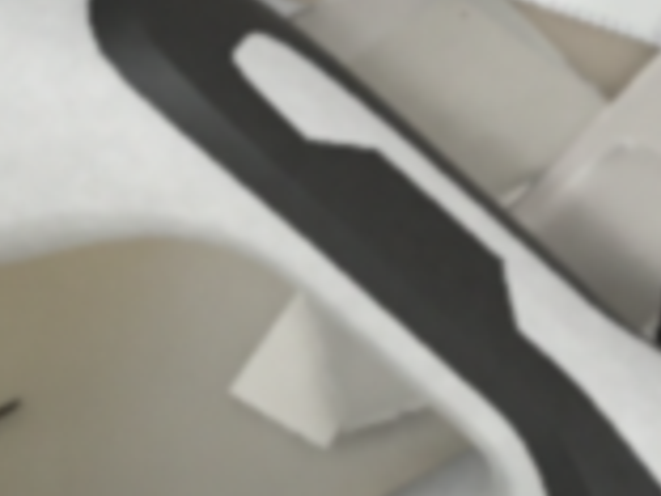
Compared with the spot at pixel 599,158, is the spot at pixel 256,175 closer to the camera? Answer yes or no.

yes

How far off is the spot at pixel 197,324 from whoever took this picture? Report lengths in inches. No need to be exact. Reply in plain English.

Approximately 34 inches.

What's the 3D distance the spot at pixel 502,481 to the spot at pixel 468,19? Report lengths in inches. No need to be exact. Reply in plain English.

23 inches

